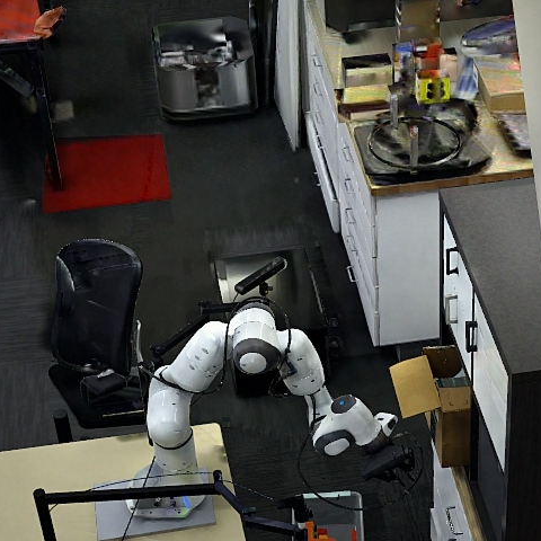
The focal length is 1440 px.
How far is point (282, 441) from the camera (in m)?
5.420
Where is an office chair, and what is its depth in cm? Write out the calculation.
Position in the image: (85, 339)
Opposite edges: (94, 239), (96, 428)
Apparent span = √((96 - 94)² + (428 - 239)²) = 189 px
Real span ≈ 64.0 cm
Depth = focal length · real span / apparent span = 1440 · 64.0 / 189 = 487.6 cm
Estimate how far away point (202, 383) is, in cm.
372.8
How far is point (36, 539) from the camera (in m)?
3.948
